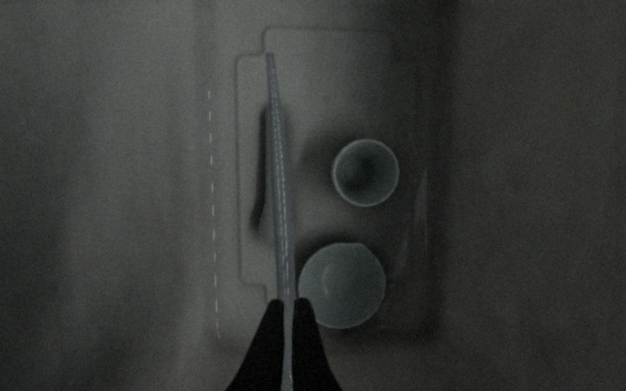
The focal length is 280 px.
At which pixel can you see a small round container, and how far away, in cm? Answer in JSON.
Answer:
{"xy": [368, 164], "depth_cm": 21.7}

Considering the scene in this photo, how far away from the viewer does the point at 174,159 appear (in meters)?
0.17

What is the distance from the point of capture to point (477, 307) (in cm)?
18.8

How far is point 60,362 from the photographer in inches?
3.64

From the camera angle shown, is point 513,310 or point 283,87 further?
point 283,87

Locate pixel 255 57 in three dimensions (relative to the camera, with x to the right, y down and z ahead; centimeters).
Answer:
(-4.2, -10.1, 20.7)

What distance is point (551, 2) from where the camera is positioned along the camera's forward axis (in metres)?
0.14

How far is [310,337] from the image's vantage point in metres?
0.07

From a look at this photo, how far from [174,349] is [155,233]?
74mm

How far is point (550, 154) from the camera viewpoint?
13.8 centimetres

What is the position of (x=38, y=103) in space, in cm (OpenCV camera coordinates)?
(-8.2, -2.8, 8.5)

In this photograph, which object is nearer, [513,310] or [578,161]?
[578,161]

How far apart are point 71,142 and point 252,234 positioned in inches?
5.38

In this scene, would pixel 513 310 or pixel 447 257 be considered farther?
pixel 447 257

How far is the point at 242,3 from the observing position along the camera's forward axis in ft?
0.67

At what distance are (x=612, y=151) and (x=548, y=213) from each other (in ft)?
0.12

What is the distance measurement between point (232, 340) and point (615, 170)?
0.819ft

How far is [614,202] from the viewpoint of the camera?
112 mm
